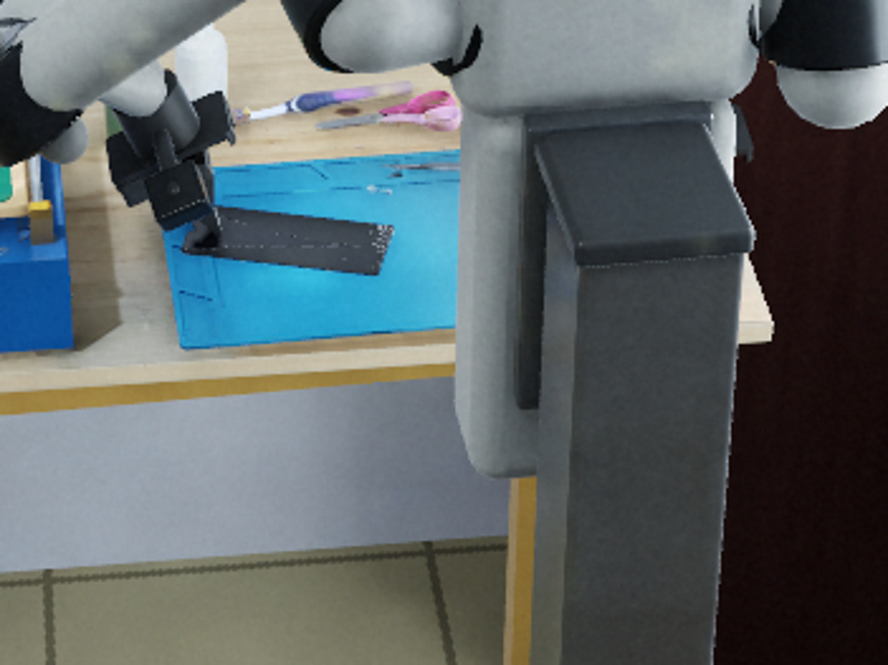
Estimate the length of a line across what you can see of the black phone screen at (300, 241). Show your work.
Actual size ≈ 15.7 cm
Endpoints: (195, 229), (386, 251)
Apparent size = √((386 − 195)² + (251 − 229)²) = 192 px
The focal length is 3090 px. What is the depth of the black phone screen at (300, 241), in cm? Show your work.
Distance = focal length × actual size ÷ apparent size = 3090 × 15.7 ÷ 192 = 252.7 cm
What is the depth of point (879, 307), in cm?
287.2
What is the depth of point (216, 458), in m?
3.372
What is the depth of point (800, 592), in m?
3.034
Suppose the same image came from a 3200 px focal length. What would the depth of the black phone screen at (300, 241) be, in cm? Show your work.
Distance = focal length × actual size ÷ apparent size = 3200 × 15.7 ÷ 192 = 261.7 cm
